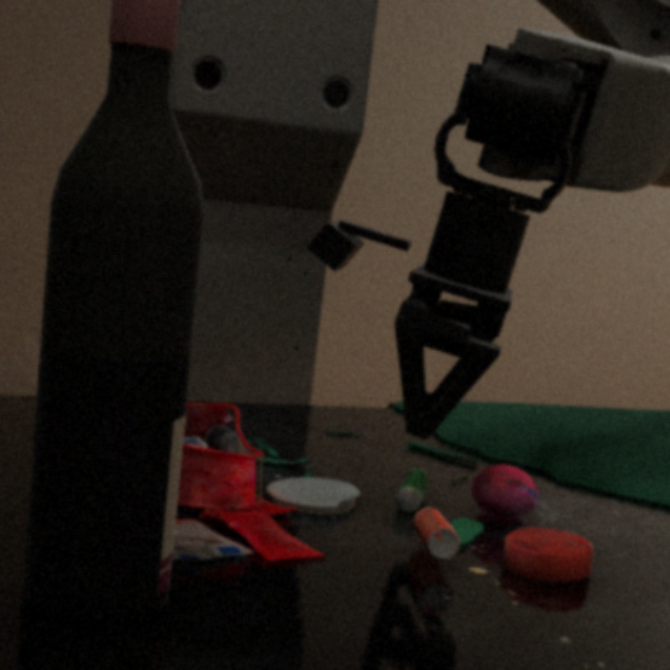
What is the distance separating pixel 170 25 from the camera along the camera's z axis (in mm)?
499

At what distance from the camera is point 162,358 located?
50.4cm

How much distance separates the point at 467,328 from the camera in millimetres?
684

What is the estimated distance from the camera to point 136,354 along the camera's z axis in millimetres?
496

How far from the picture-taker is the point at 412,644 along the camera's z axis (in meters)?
0.53

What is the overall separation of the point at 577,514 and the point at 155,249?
41.7cm

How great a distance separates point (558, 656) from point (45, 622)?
0.24 meters

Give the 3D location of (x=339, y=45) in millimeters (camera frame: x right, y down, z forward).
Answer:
(4, -262, 1018)

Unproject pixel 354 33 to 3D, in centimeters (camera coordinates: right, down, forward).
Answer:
(1.9, -27.4, 102.1)

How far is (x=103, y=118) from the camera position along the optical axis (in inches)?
19.57

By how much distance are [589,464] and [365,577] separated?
1.131ft

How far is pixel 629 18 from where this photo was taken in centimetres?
108.0

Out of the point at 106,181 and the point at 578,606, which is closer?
the point at 106,181

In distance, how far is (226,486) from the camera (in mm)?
692

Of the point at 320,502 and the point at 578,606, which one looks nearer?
the point at 578,606

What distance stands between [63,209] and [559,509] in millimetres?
446
